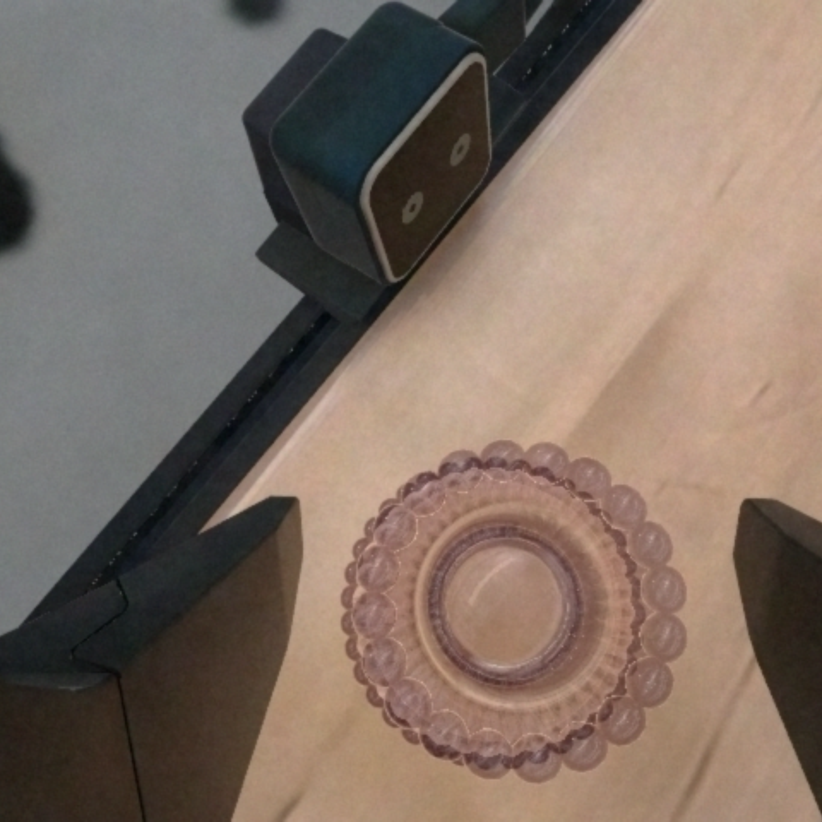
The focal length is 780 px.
the pink glass candlestick holder how wide
(Unit: millimeters) 39
